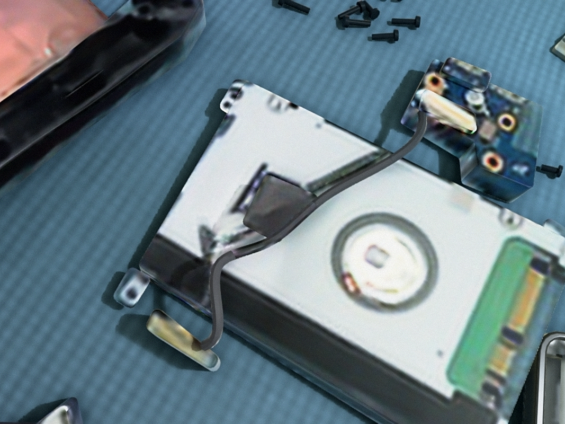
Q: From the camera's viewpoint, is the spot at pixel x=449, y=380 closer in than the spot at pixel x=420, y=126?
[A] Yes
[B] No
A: [A] Yes
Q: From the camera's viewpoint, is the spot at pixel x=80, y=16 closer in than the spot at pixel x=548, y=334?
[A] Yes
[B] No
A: [B] No
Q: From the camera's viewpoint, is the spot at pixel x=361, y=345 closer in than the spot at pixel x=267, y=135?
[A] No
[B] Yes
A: [B] Yes
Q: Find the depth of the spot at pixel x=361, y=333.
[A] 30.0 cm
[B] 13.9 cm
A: [B] 13.9 cm
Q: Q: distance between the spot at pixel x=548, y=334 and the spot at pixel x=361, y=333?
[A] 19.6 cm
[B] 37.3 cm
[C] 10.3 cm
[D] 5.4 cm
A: [D] 5.4 cm
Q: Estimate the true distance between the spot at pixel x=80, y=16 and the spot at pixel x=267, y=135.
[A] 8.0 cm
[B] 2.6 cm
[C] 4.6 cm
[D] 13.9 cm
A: [A] 8.0 cm
